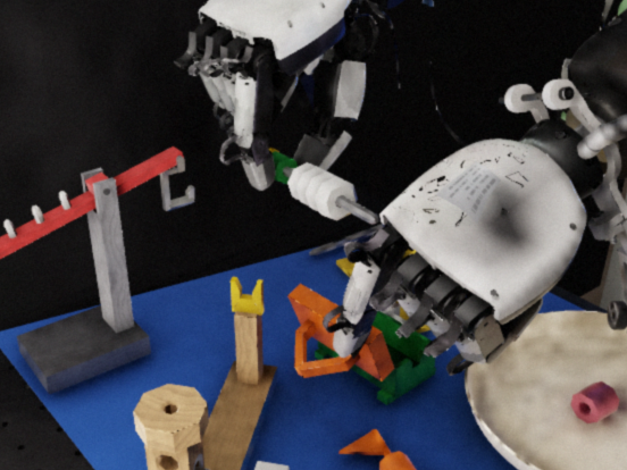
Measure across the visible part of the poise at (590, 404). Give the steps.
Real size: about 3.0 cm
Edges: (574, 414), (614, 391)
Size in pixels = sqrt((614 - 574)^2 + (414 - 391)^2) = 46 px
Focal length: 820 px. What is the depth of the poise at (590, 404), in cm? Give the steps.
Depth = focal length * real size / size in pixels = 820 * 3.0 / 46 = 53.5 cm
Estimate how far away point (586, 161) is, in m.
0.44
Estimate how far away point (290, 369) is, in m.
0.64
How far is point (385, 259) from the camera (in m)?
0.47
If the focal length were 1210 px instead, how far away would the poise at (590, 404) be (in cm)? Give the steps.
Depth = focal length * real size / size in pixels = 1210 * 3.0 / 46 = 78.9 cm
